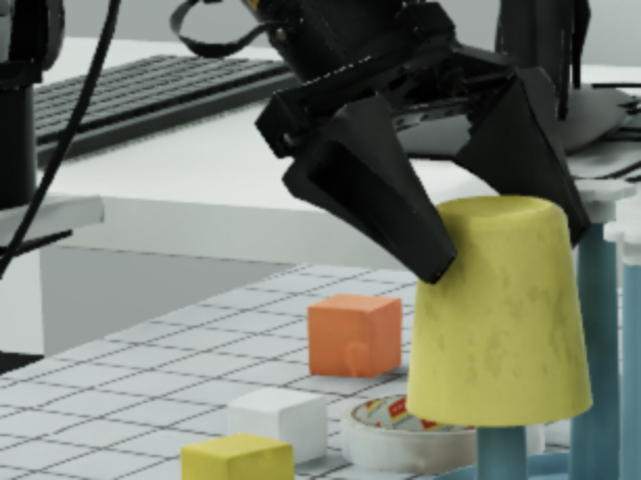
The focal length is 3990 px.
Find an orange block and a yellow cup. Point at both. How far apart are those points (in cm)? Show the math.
Orange block: pixel (358, 330), depth ≈ 192.0 cm
Yellow cup: pixel (531, 345), depth ≈ 158.6 cm
Difference in the image plane ≈ 9.5 cm
Depth difference = 192.0 - 158.6 = 33.4 cm
Distance = sqrt(difference in the image plane^2 + depth difference^2) = sqrt(9.5^2 + 33.4^2) = 34.7 cm
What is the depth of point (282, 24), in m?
1.620
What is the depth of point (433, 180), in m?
2.388
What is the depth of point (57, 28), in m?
2.071
